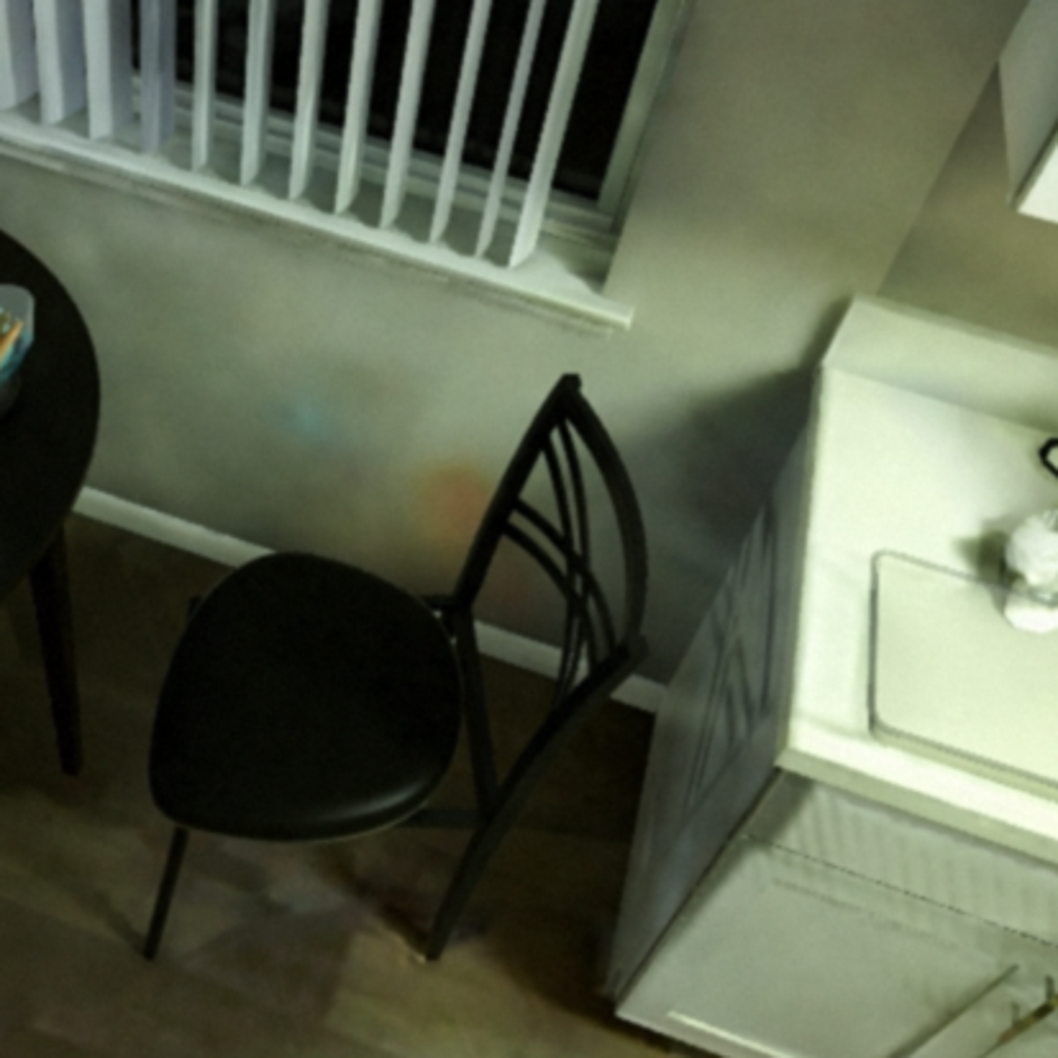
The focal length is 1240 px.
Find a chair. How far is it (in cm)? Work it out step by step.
Position in the image: (372, 726)
Edges: (293, 551), (483, 873)
Size in pixels = sqrt((483 - 293)^2 + (873 - 551)^2) = 374 px
Physical size ≈ 53.6 cm
Distance = focal length * physical size / size in pixels = 1240 * 53.6 / 374 = 177.7 cm
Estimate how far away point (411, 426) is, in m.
2.05
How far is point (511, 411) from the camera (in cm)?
196.1
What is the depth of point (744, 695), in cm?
162.1
